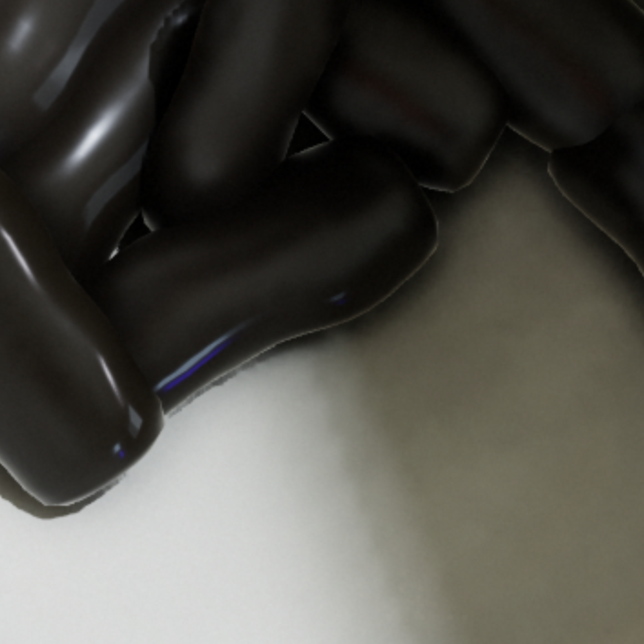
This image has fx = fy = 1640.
Camera distance of the spot at pixel (224, 461)? [m]
Approximately 0.170 m.
How far into the scene is the spot at pixel (430, 250), counting from the camera? [m]
Approximately 0.170 m.
How far does the camera sit from the spot at pixel (2, 48)? [m]
Approximately 0.163 m.
I'd like the distance from the camera to the spot at pixel (537, 166). [m]
Approximately 0.178 m.
What's the depth of the spot at pixel (233, 393) in this frame? [m]
Approximately 0.172 m.
For this image, determine the depth of the spot at pixel (422, 521). [m]
Approximately 0.166 m.
How far are the spot at pixel (537, 166) and the spot at pixel (233, 393) from each other? [m]
Approximately 0.042 m.
Give me the depth of the spot at pixel (442, 46). [m]
Approximately 0.170 m.
